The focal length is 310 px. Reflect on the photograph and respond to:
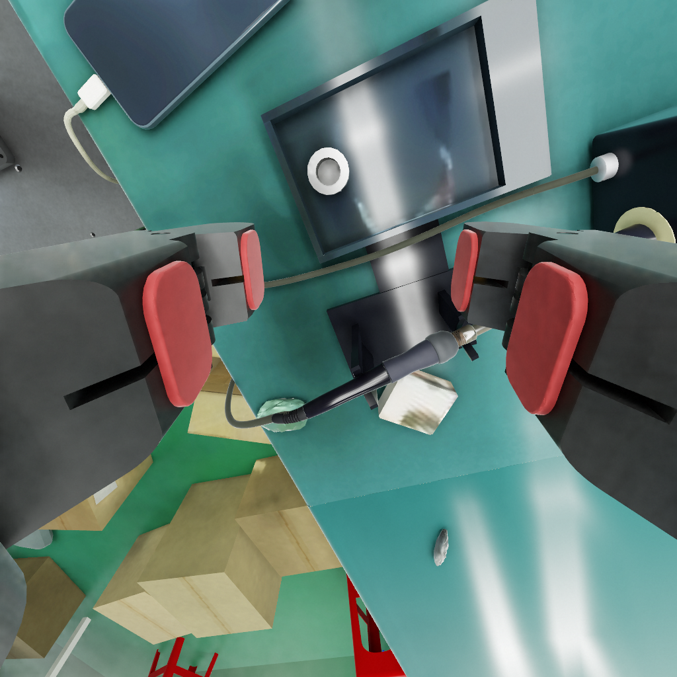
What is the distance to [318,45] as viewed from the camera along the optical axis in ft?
0.670

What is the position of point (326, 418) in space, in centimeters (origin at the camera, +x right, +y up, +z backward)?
(-1.3, -8.7, -33.6)

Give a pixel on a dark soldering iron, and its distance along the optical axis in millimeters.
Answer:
(434, 350), 214 millimeters

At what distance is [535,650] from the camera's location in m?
0.526

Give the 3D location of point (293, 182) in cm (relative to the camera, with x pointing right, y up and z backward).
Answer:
(-3.2, 11.3, -22.5)

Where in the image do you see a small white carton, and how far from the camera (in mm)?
[420, 409], 298 mm

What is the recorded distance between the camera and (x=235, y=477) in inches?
57.63

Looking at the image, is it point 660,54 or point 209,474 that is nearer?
point 660,54

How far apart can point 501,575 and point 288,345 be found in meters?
0.458

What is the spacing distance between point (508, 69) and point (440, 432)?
306 mm

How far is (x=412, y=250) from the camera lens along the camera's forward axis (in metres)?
0.253

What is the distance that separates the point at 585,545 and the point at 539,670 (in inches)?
14.23

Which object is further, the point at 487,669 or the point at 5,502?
the point at 487,669

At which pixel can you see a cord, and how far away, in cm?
(457,221), 23.8 cm

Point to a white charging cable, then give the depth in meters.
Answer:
(76,111), 0.222 meters

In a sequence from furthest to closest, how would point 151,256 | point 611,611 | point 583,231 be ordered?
point 611,611 → point 583,231 → point 151,256

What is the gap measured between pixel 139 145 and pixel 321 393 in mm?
259

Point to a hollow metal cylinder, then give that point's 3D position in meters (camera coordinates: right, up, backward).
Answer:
(326,162), at (-0.009, 0.129, -0.227)

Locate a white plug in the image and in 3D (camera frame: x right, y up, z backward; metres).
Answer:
[93, 88], at (-0.170, 0.173, -0.214)

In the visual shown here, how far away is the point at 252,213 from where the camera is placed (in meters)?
0.250

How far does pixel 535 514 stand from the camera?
384mm

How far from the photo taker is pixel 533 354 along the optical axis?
0.075 meters

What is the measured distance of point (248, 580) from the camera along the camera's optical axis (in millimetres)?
1176
